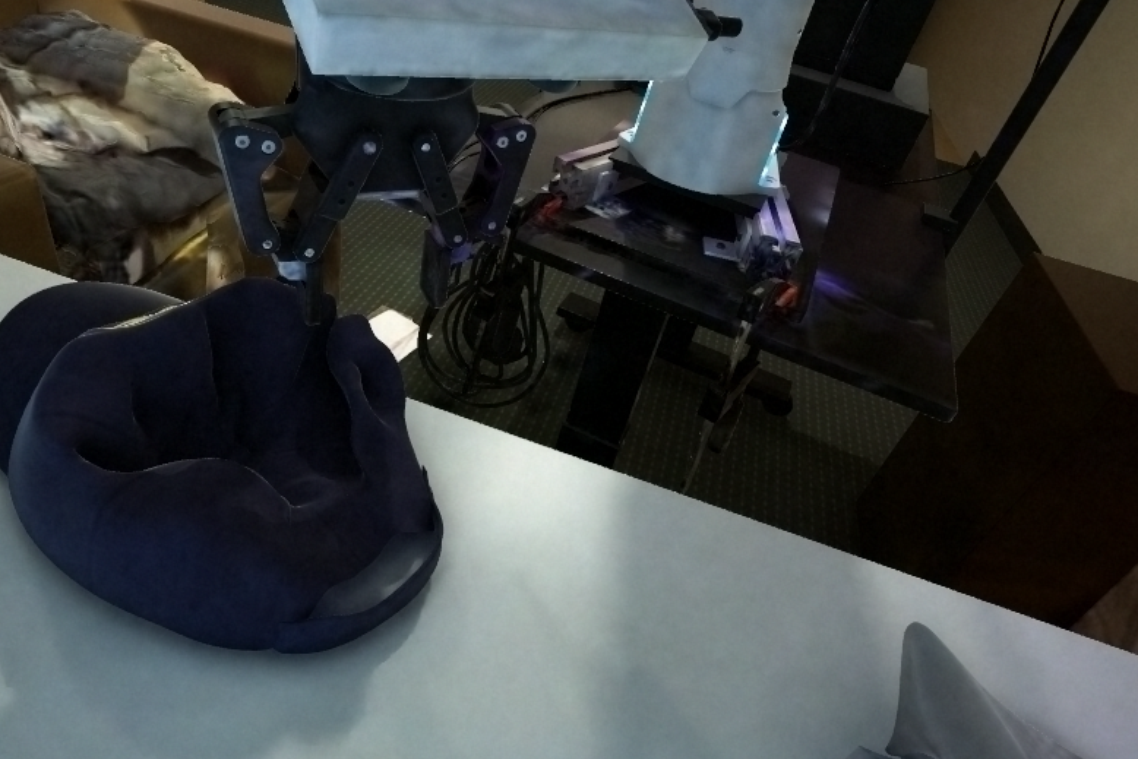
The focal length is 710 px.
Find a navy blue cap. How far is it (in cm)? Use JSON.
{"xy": [224, 533], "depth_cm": 29.8}
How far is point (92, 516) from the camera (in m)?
0.29
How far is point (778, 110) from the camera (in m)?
0.72
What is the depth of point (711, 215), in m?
0.82
